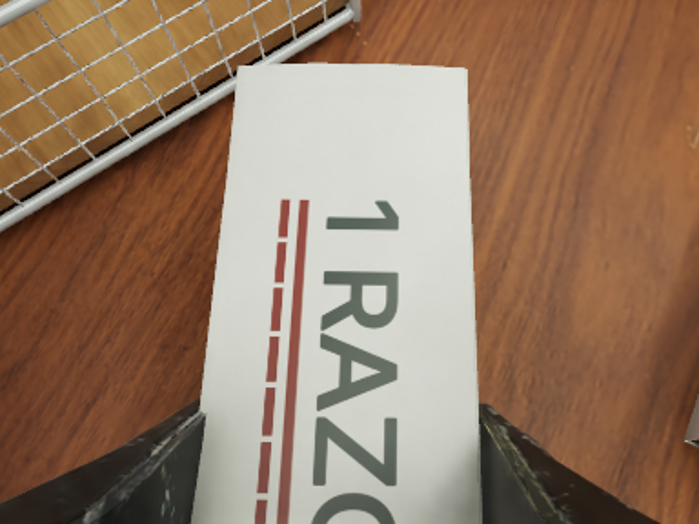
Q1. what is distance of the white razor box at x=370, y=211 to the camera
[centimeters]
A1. 14.3 centimeters.

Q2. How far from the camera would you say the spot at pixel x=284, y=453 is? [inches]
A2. 4.9 inches.

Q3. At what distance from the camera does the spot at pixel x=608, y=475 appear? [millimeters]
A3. 216 millimeters.

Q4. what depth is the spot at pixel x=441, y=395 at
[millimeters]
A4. 128 millimeters.

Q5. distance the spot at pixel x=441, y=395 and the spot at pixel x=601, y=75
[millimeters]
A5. 193 millimeters.

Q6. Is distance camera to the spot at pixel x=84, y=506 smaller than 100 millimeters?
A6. Yes.

